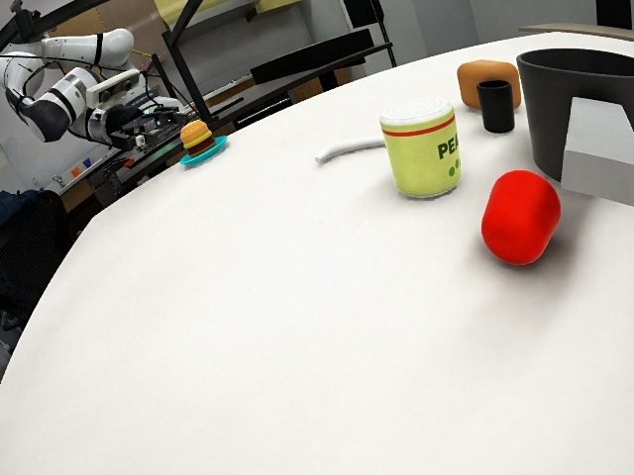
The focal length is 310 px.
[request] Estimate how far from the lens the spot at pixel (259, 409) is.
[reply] 4.1 inches.
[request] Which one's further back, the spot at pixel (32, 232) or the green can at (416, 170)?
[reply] The spot at pixel (32, 232).
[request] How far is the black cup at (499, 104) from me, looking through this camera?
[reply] 7.4 inches.
